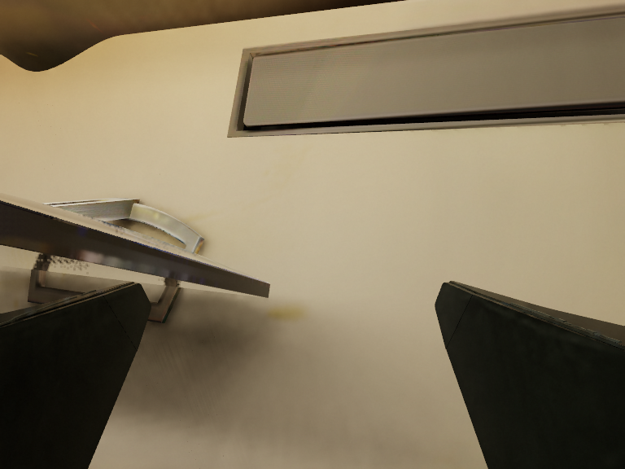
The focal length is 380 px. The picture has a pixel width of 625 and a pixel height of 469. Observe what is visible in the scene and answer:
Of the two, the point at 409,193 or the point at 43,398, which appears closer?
the point at 43,398

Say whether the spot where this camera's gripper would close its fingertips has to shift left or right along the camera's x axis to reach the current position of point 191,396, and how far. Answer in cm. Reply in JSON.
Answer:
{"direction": "left", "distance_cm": 11.8}

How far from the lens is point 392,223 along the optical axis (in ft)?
1.301

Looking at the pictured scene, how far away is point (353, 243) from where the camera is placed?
400mm

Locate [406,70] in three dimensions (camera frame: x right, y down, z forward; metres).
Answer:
(0.109, -0.189, 0.441)

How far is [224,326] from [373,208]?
0.666ft

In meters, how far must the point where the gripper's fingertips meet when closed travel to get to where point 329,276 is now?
0.291

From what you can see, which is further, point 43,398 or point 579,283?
point 579,283

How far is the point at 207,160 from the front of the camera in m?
0.475

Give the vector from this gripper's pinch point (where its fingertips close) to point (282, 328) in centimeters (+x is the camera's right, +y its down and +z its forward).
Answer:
(-2.4, 8.4, 28.4)

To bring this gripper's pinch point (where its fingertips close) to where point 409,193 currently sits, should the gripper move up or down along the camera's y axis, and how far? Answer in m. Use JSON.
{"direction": "up", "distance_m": 0.055}

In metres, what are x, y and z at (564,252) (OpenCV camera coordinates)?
(0.231, 0.016, 0.351)

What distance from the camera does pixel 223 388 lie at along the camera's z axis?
0.388 m

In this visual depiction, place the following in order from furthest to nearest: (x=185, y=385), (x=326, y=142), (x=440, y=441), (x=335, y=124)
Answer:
1. (x=335, y=124)
2. (x=326, y=142)
3. (x=185, y=385)
4. (x=440, y=441)

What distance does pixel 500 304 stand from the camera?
0.078 m

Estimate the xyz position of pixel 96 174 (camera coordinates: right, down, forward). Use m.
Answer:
(-0.289, -0.080, 0.512)

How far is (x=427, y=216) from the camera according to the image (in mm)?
390

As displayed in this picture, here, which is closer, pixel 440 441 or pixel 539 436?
pixel 539 436

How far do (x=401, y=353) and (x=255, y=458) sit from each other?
171mm

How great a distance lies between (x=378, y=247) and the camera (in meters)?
0.392

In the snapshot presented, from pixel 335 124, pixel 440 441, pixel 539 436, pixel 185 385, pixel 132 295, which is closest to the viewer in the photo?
pixel 539 436

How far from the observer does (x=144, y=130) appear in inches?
20.24

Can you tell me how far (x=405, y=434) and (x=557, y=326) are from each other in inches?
12.77

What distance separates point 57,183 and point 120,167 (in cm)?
10.0

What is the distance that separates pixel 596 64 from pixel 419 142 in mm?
191

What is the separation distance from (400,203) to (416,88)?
13.8 centimetres

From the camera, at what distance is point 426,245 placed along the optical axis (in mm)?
382
